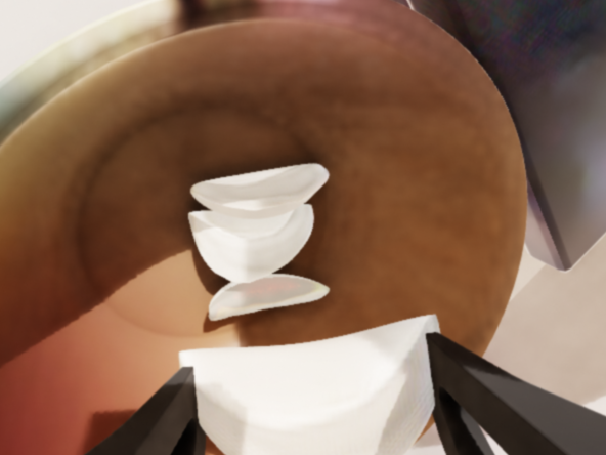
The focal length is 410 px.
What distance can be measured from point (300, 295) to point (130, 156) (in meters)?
0.107

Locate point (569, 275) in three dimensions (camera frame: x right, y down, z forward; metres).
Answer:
(0.217, 0.039, 0.340)

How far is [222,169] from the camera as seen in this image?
191 millimetres

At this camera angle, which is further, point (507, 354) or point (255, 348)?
point (507, 354)

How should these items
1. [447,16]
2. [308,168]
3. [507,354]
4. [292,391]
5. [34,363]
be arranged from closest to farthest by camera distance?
1. [292,391]
2. [447,16]
3. [34,363]
4. [308,168]
5. [507,354]

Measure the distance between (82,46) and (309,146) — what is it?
139 mm

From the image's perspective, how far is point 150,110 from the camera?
16.5 centimetres

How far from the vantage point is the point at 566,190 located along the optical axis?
18.0cm

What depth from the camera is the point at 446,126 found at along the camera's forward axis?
0.486ft

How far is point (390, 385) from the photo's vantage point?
0.103 m

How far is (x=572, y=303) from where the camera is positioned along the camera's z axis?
32.6 cm

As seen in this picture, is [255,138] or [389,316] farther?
[389,316]

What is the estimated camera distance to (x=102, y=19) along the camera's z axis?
2.91 inches

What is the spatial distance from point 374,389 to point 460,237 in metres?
0.100

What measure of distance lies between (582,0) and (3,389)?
0.233 meters

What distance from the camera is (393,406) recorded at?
0.103 m

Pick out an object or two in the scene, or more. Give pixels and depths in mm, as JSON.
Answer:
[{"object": "raw dumpling", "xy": [336, 410], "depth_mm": 103}]

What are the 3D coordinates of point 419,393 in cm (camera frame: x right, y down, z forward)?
(2.9, 4.1, 10.3)
